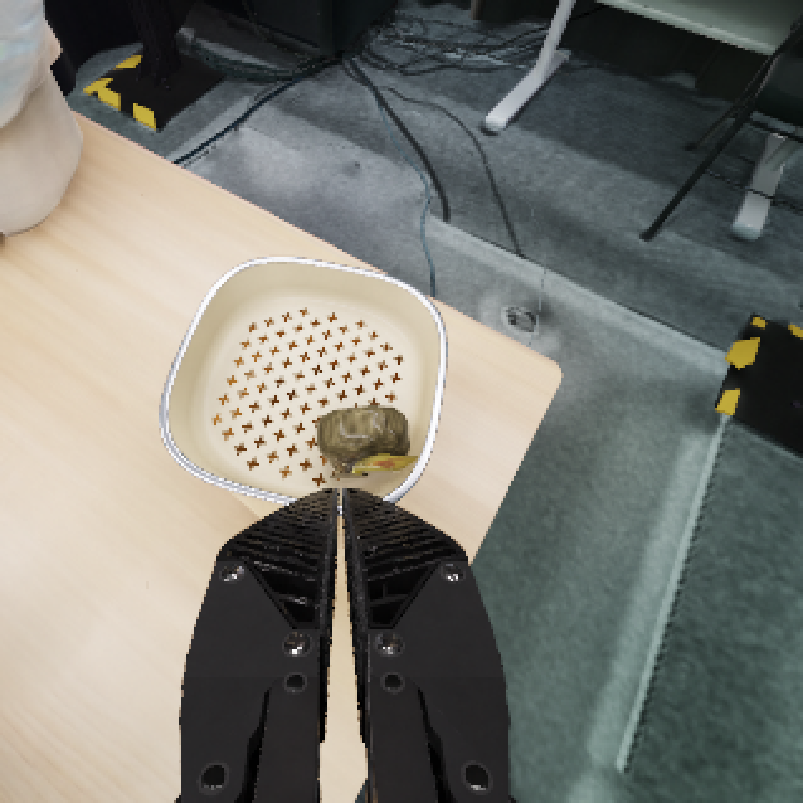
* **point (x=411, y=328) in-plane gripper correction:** Right 4.4 cm and up 3.2 cm.
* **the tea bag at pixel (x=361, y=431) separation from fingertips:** 6.3 cm.
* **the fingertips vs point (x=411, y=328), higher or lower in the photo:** Lower.
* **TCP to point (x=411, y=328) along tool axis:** 14.0 cm.
